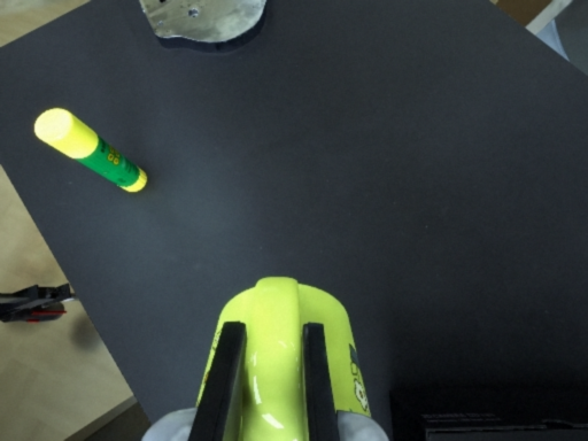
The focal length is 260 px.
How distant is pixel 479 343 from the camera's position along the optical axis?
0.28 meters

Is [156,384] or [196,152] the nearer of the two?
[156,384]

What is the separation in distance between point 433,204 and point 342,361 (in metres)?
0.26

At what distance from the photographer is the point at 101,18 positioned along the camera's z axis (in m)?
0.39

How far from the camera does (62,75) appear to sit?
14.15 inches

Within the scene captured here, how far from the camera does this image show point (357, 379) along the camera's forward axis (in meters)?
0.12

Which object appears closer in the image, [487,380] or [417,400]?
[417,400]

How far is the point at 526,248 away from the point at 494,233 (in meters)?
0.04

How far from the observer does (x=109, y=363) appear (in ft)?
3.06

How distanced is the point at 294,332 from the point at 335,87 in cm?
35.3

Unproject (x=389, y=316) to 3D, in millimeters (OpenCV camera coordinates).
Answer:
(103, 103, 283)

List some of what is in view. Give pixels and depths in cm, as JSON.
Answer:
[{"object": "black box", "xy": [433, 412], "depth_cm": 21.6}]

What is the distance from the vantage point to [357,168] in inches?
12.88

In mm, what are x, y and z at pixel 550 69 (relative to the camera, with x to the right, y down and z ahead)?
(358, -211, 367)

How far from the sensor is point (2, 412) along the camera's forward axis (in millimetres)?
892

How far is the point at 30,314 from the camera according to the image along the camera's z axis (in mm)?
386

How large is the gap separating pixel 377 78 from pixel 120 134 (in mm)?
349

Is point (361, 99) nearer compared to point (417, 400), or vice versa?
point (417, 400)
